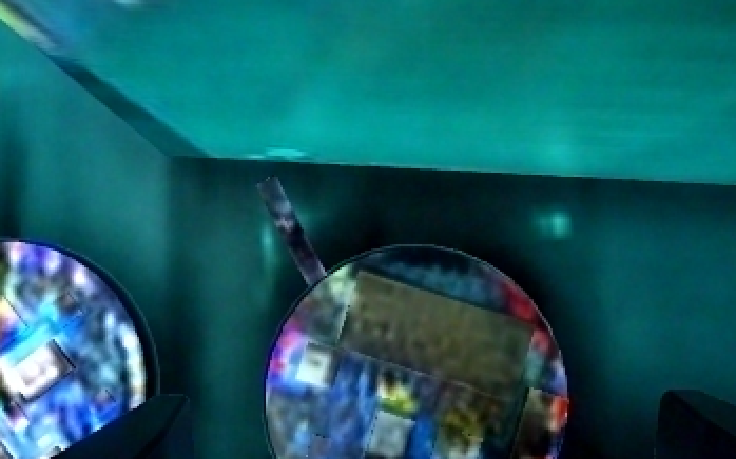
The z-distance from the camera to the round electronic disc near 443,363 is 0.126 meters.
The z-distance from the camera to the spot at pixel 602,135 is 0.108 meters.
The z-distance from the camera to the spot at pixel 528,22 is 0.071 meters.
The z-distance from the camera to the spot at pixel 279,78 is 0.091 meters.
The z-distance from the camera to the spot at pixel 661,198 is 0.142 meters.
